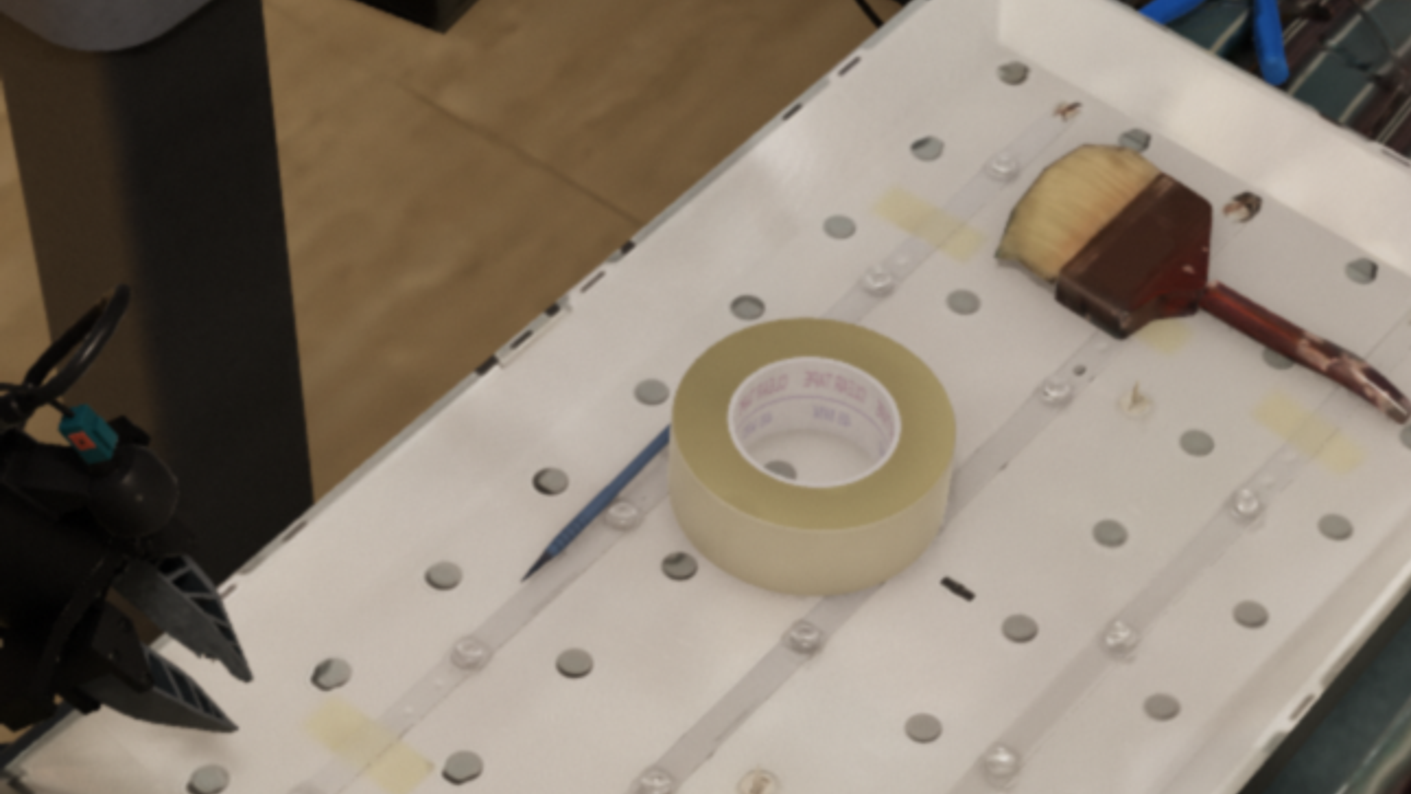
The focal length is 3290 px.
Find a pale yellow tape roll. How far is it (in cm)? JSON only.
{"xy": [709, 440], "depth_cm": 152.4}
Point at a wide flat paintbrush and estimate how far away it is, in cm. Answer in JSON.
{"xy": [1103, 215], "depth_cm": 167.2}
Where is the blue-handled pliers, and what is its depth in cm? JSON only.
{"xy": [1160, 9], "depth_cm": 179.9}
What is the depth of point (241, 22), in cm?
180.4
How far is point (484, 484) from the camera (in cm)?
155.9
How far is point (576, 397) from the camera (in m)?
1.596
